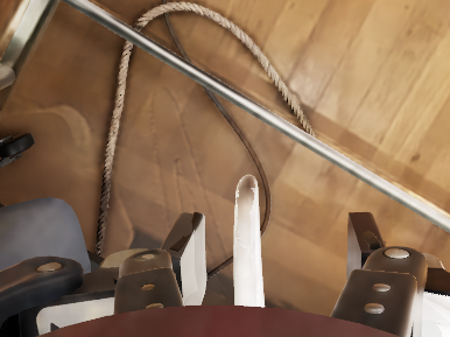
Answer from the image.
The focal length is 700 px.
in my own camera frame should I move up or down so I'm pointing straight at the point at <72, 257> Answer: It has to go down to point at the point at <72, 257>.
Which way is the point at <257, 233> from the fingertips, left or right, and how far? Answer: Just about 0.7 centimeters to the left.
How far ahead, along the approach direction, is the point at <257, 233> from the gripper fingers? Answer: 2.1 centimeters ahead.
